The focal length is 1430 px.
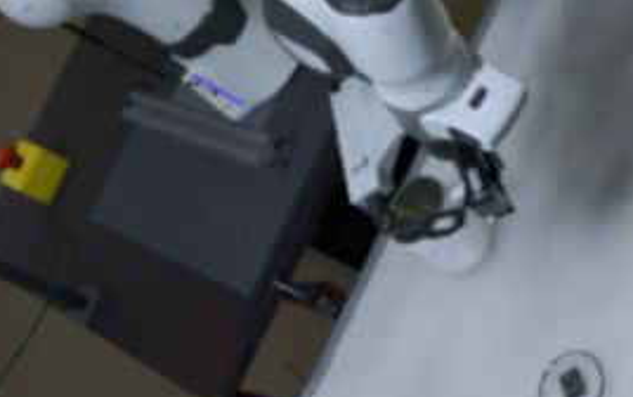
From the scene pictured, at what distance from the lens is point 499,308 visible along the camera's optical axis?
1.57m

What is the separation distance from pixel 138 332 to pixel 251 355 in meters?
0.22

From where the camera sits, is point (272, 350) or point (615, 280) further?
point (272, 350)

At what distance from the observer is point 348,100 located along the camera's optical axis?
131.7 cm

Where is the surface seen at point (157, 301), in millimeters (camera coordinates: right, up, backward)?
(-211, -136, -1915)

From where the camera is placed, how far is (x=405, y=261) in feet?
5.62

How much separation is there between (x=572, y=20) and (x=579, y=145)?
0.17 m

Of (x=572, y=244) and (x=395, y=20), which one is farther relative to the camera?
(x=572, y=244)

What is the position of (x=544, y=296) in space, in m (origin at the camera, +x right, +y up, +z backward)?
(0.246, -0.106, -1.536)

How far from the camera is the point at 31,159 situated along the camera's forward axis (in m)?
2.18

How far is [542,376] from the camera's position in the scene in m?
1.50

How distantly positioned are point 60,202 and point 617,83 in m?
0.96

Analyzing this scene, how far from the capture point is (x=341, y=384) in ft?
5.61

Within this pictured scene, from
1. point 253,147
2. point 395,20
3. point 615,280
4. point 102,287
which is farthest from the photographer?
point 102,287

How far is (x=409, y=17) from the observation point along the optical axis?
3.732 feet

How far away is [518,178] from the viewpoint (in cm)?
163.2

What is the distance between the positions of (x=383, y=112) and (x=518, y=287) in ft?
1.20

